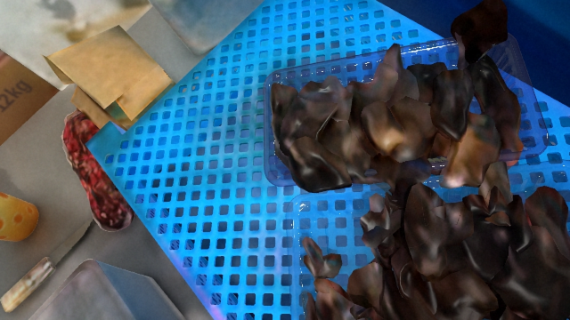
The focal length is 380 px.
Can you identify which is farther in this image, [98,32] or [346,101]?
[98,32]

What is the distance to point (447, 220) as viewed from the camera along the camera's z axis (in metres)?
0.291

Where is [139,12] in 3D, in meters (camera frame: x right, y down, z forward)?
(-0.297, -0.301, 0.778)

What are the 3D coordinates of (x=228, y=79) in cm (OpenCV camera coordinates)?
(-6.7, -9.6, 45.3)

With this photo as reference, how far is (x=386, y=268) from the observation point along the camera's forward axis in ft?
1.079

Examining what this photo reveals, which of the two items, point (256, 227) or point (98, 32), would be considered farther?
point (98, 32)

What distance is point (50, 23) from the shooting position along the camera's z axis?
674mm

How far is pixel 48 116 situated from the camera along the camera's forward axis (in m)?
0.747

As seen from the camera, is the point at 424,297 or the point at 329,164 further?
the point at 329,164

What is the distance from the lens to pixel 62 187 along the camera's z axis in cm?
67.0

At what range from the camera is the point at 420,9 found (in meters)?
0.539

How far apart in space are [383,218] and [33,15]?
0.676 metres

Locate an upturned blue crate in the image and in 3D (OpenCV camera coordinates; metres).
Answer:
(134,155), at (-0.216, -0.007, 0.549)

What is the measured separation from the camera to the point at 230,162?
0.603m

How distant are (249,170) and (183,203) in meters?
0.080

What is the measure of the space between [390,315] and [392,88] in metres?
0.196

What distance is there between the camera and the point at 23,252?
2.095 feet

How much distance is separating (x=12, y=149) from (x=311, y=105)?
0.671 meters
